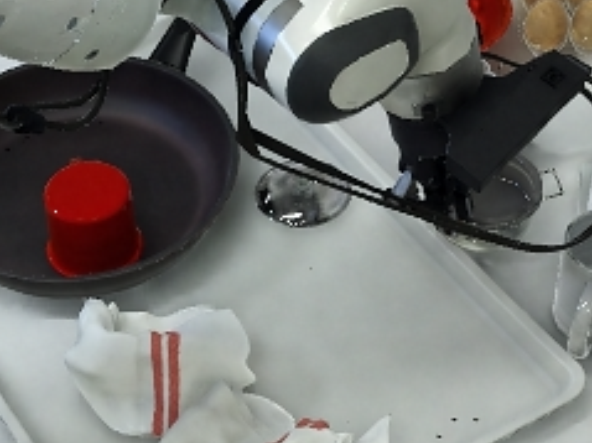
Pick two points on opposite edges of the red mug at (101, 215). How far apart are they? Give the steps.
Real size ≈ 7.9 cm
Endpoints: (47, 219), (133, 214)
Size in the image = √((133 − 47)² + (219 − 214)²) = 86 px
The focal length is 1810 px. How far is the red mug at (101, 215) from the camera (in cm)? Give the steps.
Distance from the camera = focal length × real size / size in the image = 1810 × 7.9 / 86 = 166.3 cm
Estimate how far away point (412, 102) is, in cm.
141.8
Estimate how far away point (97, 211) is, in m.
1.644
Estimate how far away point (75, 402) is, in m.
1.615
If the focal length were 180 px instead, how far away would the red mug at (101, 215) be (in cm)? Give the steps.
Distance from the camera = focal length × real size / size in the image = 180 × 7.9 / 86 = 16.5 cm
